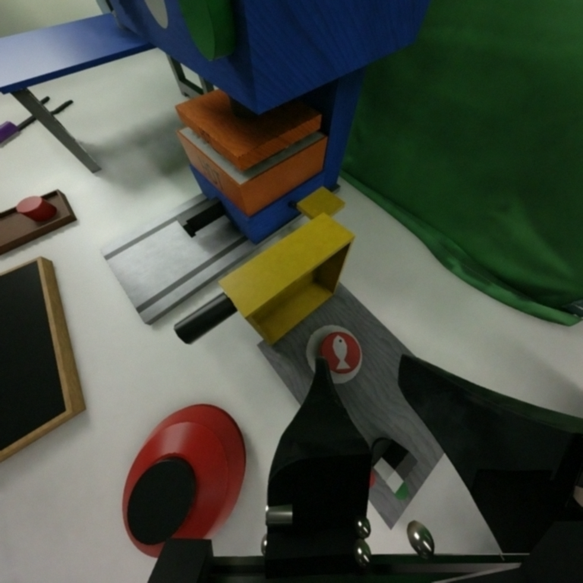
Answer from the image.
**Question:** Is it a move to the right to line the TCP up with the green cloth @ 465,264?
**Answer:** Yes

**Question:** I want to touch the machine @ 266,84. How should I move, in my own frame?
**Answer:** Left by 5.9 centimetres; up by 17.0 centimetres; forward by 2.9 centimetres

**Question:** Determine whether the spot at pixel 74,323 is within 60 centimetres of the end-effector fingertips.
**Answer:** Yes

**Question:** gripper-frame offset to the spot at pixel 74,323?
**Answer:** Left by 32.7 centimetres; down by 1.8 centimetres; forward by 11.9 centimetres

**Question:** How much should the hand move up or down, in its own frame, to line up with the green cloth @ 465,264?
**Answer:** Up by 5.5 centimetres

